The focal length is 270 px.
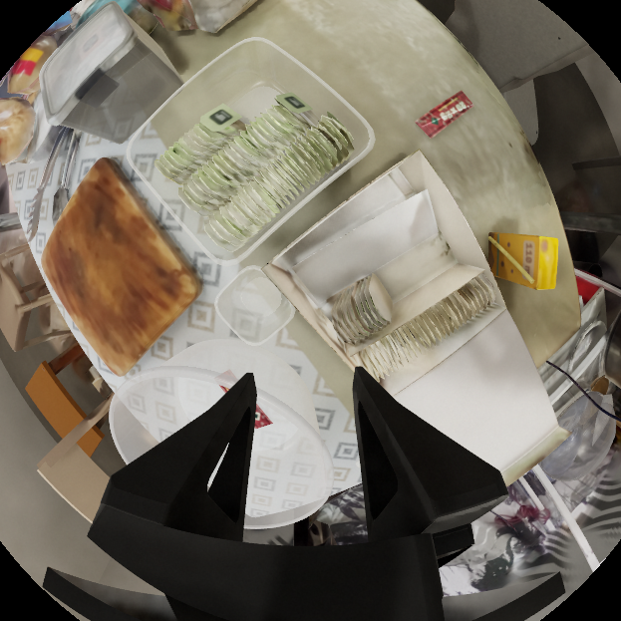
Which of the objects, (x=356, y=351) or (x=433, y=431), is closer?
(x=433, y=431)

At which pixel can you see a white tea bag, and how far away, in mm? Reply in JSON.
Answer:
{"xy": [385, 301], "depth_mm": 240}

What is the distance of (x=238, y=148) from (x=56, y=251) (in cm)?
28.4

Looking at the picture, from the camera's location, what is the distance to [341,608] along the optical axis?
2.3 cm

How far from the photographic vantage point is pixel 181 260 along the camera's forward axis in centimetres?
23.9

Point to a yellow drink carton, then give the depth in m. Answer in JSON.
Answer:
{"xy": [511, 254], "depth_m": 0.207}

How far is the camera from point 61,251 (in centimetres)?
22.9

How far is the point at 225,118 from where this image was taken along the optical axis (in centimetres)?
17.9

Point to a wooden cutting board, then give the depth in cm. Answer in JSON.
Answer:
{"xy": [123, 294], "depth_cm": 24.5}

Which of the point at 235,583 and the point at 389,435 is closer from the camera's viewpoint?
the point at 235,583

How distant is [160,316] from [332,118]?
0.25m

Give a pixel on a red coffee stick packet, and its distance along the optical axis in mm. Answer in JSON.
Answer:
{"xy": [447, 111], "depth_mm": 203}

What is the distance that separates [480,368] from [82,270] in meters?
0.45

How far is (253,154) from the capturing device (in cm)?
18.4

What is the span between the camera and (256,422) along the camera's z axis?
30.6cm

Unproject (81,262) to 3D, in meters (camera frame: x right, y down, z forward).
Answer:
(-0.277, -0.058, 0.234)

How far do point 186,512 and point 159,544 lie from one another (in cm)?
1.2

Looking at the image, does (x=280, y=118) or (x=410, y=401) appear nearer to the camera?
(x=280, y=118)

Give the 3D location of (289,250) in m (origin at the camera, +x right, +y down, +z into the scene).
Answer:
(-0.020, -0.058, 0.252)

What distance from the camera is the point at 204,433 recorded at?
0.06 m

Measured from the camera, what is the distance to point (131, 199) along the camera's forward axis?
0.22 m
